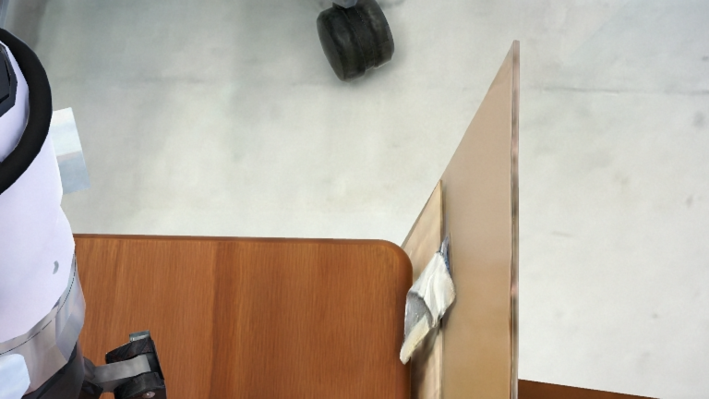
Input: what is distance of the crumpled silvery wrapper near <432, 307> to the camera
Output: 124 centimetres
Input: What's the depth to the point at <245, 380>?
Output: 126 centimetres
Input: In this picture, how far from the camera is the point at <93, 361>?
Output: 127 centimetres
Input: Using depth, how far is the point at <245, 380> from the point at <93, 361>?
Output: 8 centimetres
Input: The point at <511, 392> — depth?
Output: 108 centimetres
